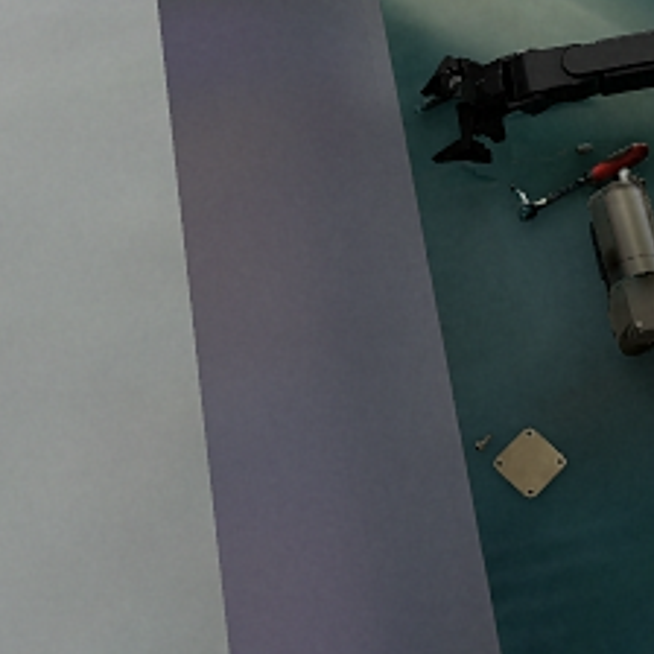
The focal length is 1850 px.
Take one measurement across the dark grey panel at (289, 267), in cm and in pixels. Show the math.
Real size ≈ 26.7 cm
Edge pixels: (190, 286), (425, 242)
Size in the image = √((425 − 190)² + (286 − 242)²) = 239 px
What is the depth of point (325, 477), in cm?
193.3
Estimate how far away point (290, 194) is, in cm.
210.5
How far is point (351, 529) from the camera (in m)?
1.901
